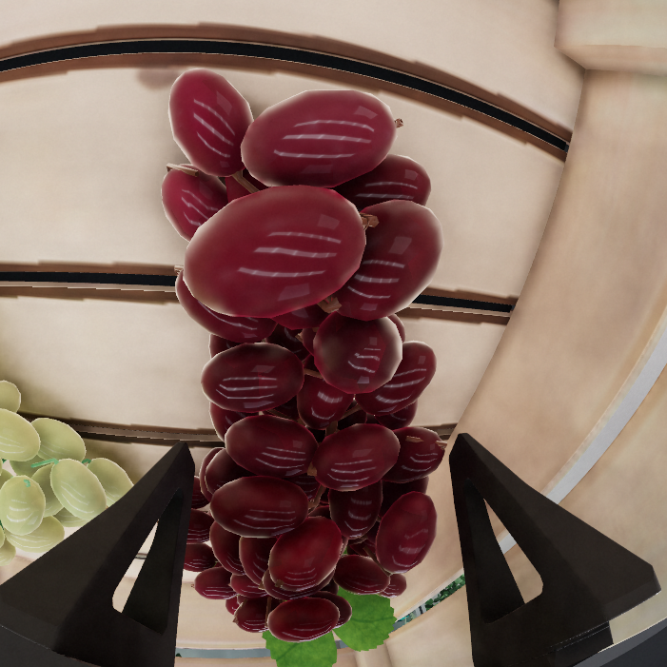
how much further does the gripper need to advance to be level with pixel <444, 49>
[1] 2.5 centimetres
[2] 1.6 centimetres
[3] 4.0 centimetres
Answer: [3]
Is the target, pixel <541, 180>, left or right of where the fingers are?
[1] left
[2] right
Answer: [2]
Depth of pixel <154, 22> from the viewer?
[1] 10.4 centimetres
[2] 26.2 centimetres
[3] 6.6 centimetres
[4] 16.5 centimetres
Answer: [3]
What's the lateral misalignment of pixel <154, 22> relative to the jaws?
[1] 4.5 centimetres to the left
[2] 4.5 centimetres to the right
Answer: [1]
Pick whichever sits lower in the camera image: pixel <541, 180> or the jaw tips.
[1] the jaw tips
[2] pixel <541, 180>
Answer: [1]
